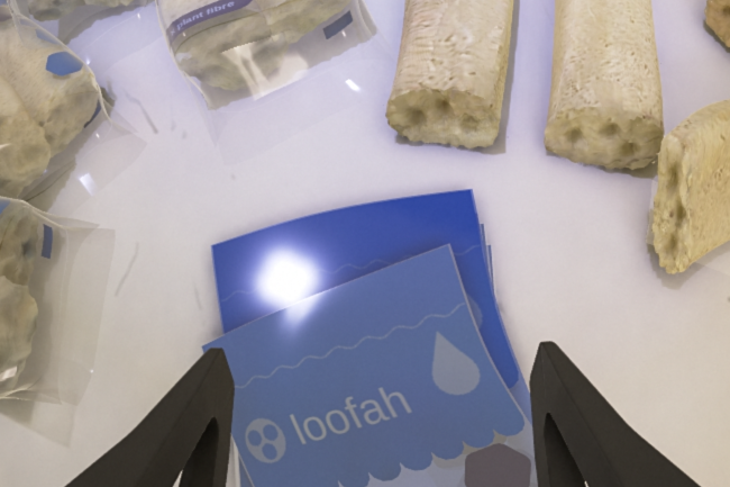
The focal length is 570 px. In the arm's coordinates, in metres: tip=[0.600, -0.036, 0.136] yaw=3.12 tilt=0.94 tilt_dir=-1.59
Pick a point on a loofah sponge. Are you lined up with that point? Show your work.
Loofah sponge: at (726, 174)
Spot straight below the gripper: (389, 384)
Offset right in the image ~ 0.171 m
Offset up in the image ~ 0.098 m
Image right, in the arm's axes = (cos(yaw), sin(yaw)) = (cos(3.12), sin(3.12)) = (-1.000, 0.022)
Image up, in the arm's axes = (-sin(yaw), cos(yaw)) = (-0.022, -1.000)
Move = offset right * image right + offset up * image up = 0.171 * (-1.000, 0.022) + 0.098 * (-0.022, -1.000) = (-0.173, -0.094) m
Goal = tip + move = (0.600, -0.036) + (-0.173, -0.094) = (0.427, -0.130) m
Distance to move = sqrt((-0.173)**2 + (-0.094)**2) = 0.197 m
Lined up (within 0.02 m)? 0.197 >= 0.02, so no
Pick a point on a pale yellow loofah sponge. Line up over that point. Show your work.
Pale yellow loofah sponge: at (438, 14)
Spot straight below the gripper: (389, 384)
Offset right in the image ~ 0.027 m
Offset up in the image ~ 0.188 m
Image right, in the arm's axes = (cos(yaw), sin(yaw)) = (cos(3.12), sin(3.12)) = (-1.000, 0.022)
Image up, in the arm's axes = (-sin(yaw), cos(yaw)) = (-0.022, -1.000)
Move = offset right * image right + offset up * image up = 0.027 * (-1.000, 0.022) + 0.188 * (-0.022, -1.000) = (-0.031, -0.187) m
Goal = tip + move = (0.600, -0.036) + (-0.031, -0.187) = (0.569, -0.223) m
Distance to move = sqrt((-0.031)**2 + (-0.187)**2) = 0.190 m
Lined up to begin with (within 0.02 m)? 0.190 >= 0.02, so no
